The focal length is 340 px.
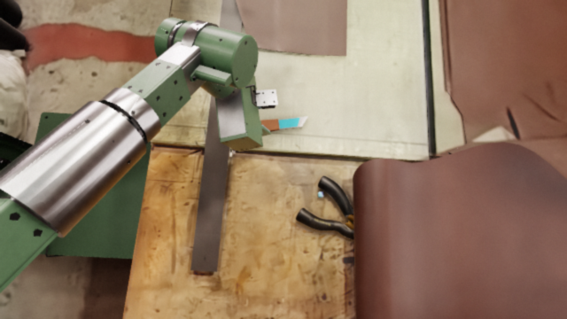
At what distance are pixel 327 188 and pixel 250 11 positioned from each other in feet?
1.373

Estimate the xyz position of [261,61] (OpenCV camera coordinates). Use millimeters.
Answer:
(-46, -209, 723)

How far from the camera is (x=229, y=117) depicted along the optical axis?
19.08 inches

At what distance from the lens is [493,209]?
26.27 inches

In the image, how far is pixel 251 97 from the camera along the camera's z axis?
0.524 m

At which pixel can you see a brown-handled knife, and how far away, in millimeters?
(284, 123), 686 millimeters

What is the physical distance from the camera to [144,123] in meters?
0.278

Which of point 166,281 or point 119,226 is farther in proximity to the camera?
point 119,226

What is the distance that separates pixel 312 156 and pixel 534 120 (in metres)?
0.479

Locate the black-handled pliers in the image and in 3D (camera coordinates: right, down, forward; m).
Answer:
(330, 186), at (0.091, 0.053, 0.667)

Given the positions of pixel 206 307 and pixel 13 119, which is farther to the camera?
pixel 13 119

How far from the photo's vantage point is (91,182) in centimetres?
24.2

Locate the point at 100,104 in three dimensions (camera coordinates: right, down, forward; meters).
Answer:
(-0.140, -0.043, 0.260)

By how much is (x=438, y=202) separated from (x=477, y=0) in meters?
0.488

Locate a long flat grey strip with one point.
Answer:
(213,198)

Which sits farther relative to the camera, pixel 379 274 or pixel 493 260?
pixel 493 260

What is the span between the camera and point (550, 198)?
0.677m

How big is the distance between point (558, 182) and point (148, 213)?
2.698ft

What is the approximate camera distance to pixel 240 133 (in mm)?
476

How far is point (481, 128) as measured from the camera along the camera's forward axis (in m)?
0.708
